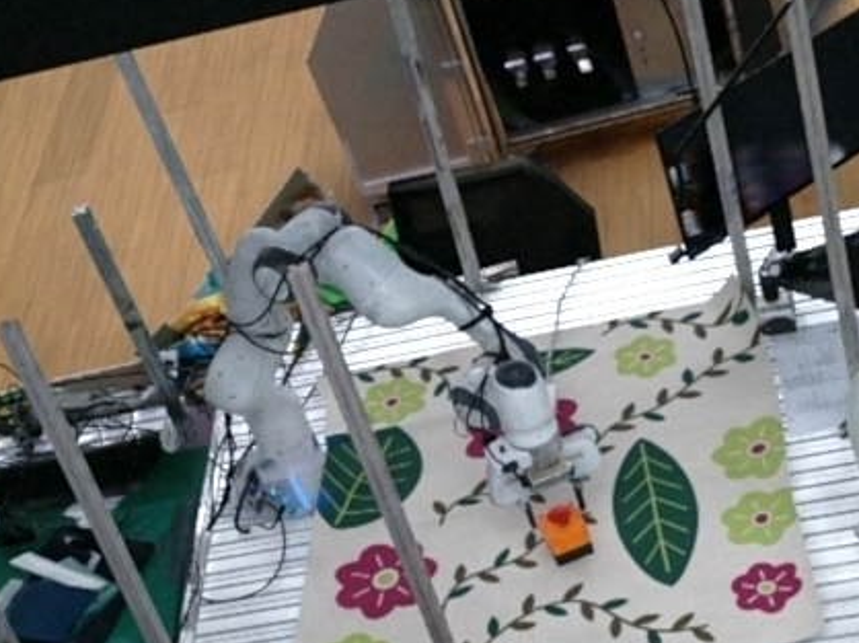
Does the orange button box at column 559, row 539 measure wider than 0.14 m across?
no

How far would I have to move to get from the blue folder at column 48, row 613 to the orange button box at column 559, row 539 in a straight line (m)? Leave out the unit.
1.04

